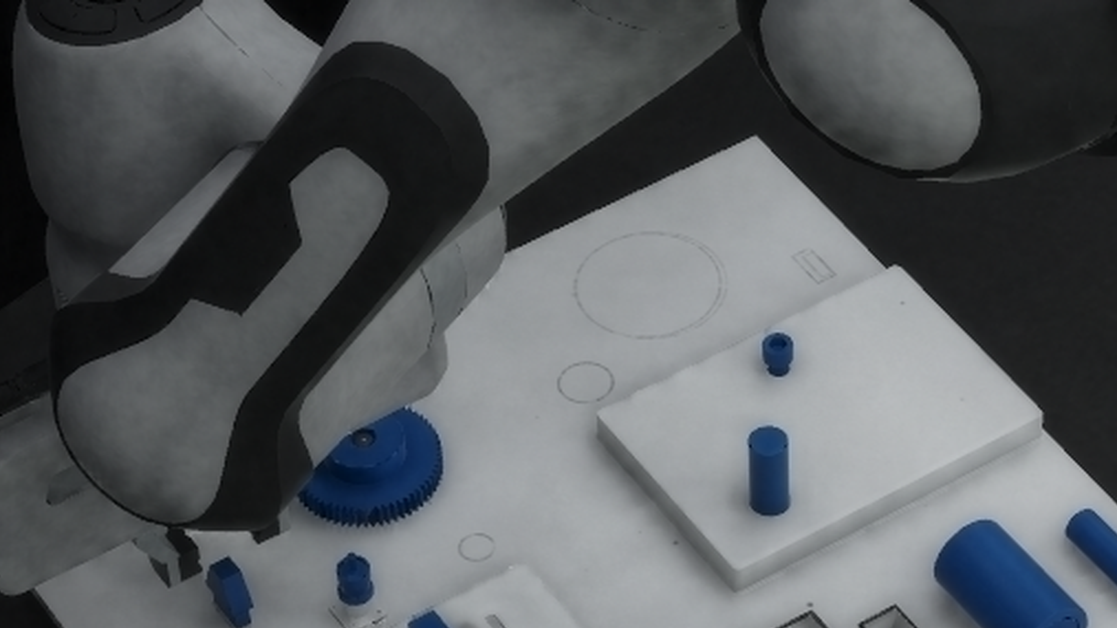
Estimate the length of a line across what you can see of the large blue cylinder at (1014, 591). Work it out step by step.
Physical size ≈ 3.3 cm
Edges: (980, 626), (1040, 566)
Size in the image = √((1040 − 980)² + (626 − 566)²) = 85 px
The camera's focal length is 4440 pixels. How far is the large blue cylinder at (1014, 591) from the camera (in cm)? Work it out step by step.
Distance from the camera = focal length × physical size / size in the image = 4440 × 3.3 / 85 = 172.4 cm
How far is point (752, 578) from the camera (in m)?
1.77
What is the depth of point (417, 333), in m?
1.51
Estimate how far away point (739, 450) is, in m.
1.80
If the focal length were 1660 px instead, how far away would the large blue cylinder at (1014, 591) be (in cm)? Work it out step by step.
Distance from the camera = focal length × physical size / size in the image = 1660 × 3.3 / 85 = 64.4 cm
